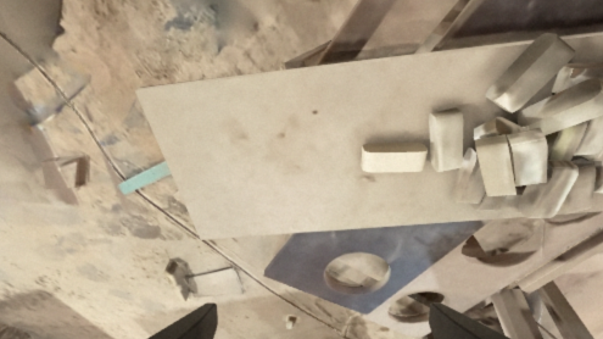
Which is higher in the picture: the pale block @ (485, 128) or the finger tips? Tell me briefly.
In the picture, the pale block @ (485, 128) appears higher than the finger tips.
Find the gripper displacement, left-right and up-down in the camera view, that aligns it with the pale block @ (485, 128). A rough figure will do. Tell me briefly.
That's 16 cm right and 6 cm up.
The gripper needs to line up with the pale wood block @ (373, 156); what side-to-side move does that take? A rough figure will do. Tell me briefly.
It's 6 cm right.
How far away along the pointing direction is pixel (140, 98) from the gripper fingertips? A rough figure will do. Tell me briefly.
17 cm ahead.
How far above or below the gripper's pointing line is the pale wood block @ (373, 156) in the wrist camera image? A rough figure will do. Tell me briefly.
Shift 3 cm up to line up.
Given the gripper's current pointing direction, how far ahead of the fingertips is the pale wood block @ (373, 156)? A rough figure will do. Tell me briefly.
Around 16 cm to go.
